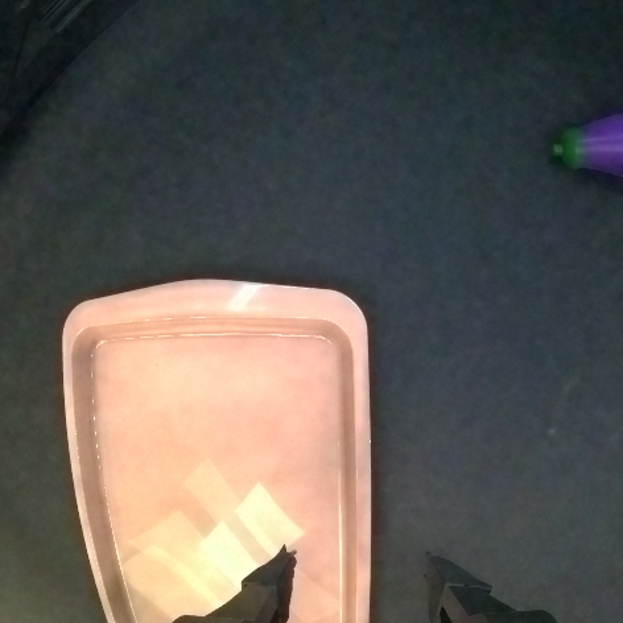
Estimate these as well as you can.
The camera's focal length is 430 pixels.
- Does the gap between the lens and the point at <518, 547> exceed 13 centimetres? Return JSON.
- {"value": true}
- Distance, the point at <251, 387> to the point at <518, 547> (cm)? Return JSON.
- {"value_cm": 15.5}
- How far does the point at <614, 349> lie from the point of view of this shot (cm)? Return JSON.
- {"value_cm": 17.7}
- Quick one: depth of the point at <251, 387> (cm)? Return JSON.
- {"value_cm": 19.0}
